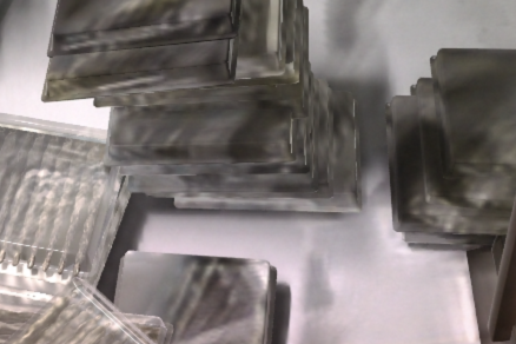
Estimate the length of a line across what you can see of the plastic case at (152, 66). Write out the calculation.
Actual span ≈ 17.3 cm
Edge pixels: (41, 100), (239, 41)
Apparent span = √((239 - 41)² + (100 - 41)²) = 207 px
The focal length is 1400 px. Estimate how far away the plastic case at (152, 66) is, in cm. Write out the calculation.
Distance from the camera = focal length × actual span / apparent span = 1400 × 17.3 / 207 = 117.0 cm
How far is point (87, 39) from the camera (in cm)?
117.5
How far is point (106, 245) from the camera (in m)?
1.294
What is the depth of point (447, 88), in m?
1.352
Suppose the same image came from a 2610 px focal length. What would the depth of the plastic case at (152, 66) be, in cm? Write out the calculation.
Distance from the camera = focal length × actual span / apparent span = 2610 × 17.3 / 207 = 218.1 cm
